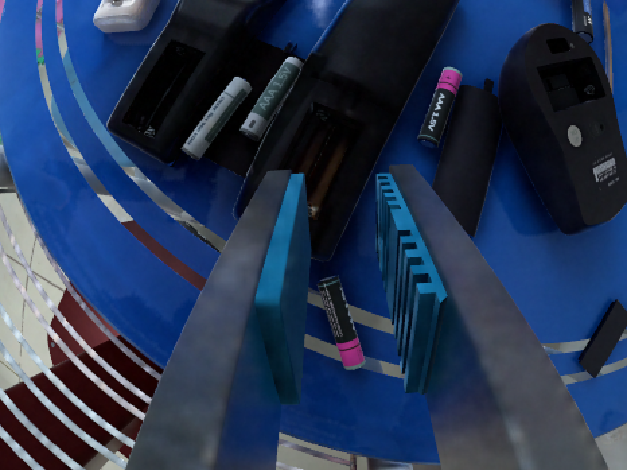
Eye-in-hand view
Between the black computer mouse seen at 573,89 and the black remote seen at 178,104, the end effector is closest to the black remote.
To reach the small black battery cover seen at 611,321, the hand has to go right.
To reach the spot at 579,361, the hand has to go right.
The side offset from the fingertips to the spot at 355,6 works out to one centimetre to the right.
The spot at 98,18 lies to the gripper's left.
